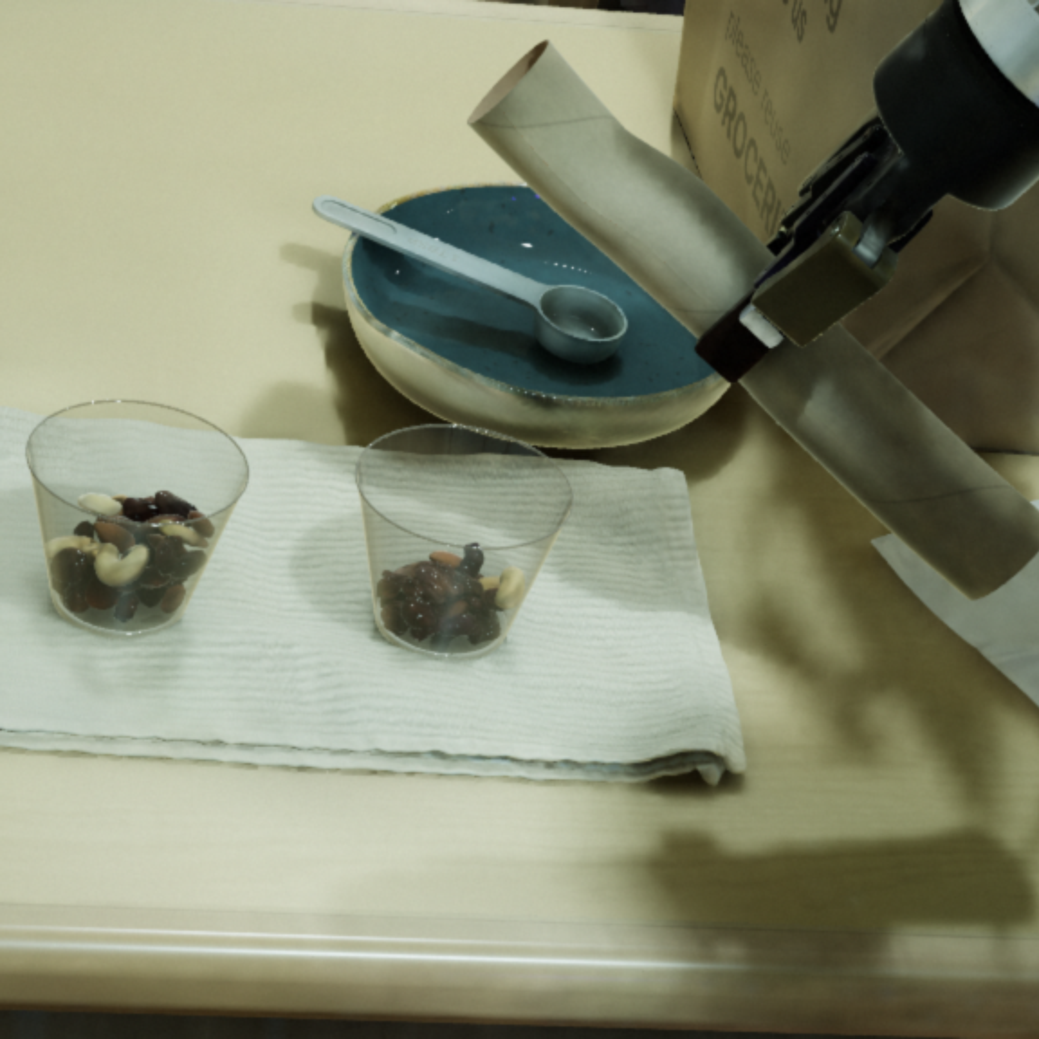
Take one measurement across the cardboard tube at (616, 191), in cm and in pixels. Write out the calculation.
Real size ≈ 4.5 cm
Edge pixels: (580, 232), (656, 149)
Size in pixels = √((656 - 580)² + (232 - 149)²) = 113 px
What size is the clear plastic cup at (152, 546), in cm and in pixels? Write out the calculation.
Real size ≈ 9.5 cm
Edge pixels: (126, 400), (167, 627)
Size in pixels = √((167 - 126)² + (627 - 400)²) = 231 px
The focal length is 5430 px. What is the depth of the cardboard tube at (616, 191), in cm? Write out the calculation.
Distance from the camera = focal length × real size / size in pixels = 5430 × 4.5 / 113 = 216.2 cm
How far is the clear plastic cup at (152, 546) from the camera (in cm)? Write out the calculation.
Distance from the camera = focal length × real size / size in pixels = 5430 × 9.5 / 231 = 223.3 cm
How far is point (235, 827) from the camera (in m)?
2.090
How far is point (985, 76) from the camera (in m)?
2.019
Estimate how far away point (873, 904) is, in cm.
211.8
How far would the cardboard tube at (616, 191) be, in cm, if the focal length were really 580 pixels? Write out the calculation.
Distance from the camera = focal length × real size / size in pixels = 580 × 4.5 / 113 = 23.1 cm
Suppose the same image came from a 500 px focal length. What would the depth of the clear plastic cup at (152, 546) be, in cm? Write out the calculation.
Distance from the camera = focal length × real size / size in pixels = 500 × 9.5 / 231 = 20.6 cm
